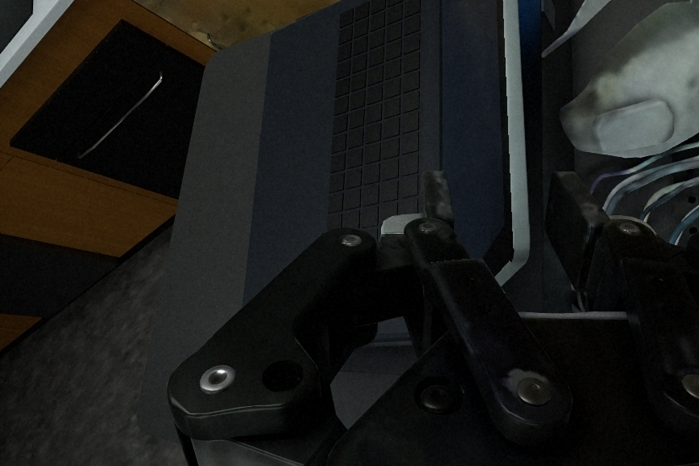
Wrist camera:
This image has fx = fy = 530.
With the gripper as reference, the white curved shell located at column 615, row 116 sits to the right.
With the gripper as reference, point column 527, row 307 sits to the right.
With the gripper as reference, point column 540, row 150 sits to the right.
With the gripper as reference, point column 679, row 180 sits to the right.
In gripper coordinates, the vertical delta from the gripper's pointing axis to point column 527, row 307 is sixteen centimetres down.
